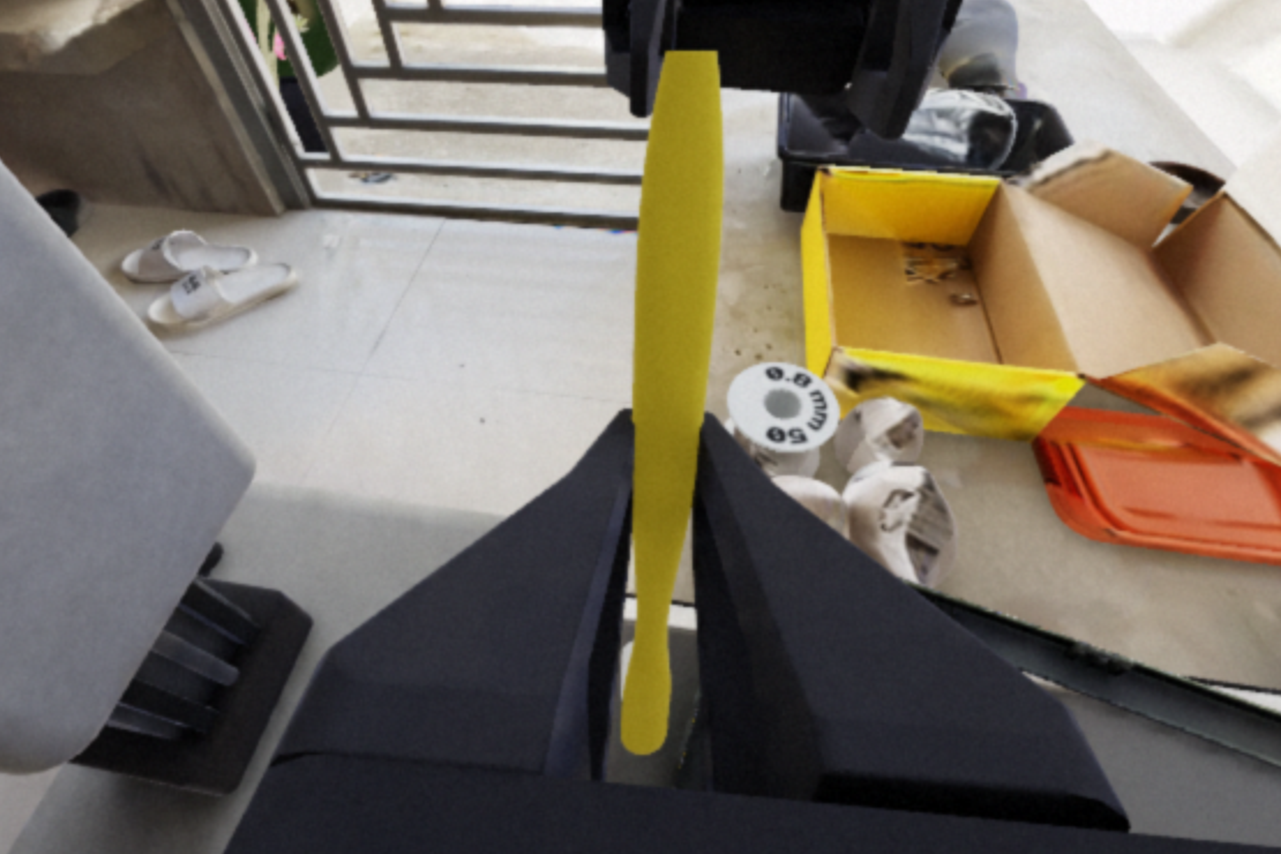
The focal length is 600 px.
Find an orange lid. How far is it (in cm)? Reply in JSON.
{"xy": [1252, 511], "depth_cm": 29.9}
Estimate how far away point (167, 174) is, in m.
1.39
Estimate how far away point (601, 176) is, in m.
1.28
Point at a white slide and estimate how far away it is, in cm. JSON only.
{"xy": [181, 261], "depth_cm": 130.2}
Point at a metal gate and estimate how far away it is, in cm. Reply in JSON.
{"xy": [395, 68], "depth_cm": 116.1}
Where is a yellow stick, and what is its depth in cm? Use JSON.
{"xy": [693, 88], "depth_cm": 7.8}
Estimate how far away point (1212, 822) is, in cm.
18.2
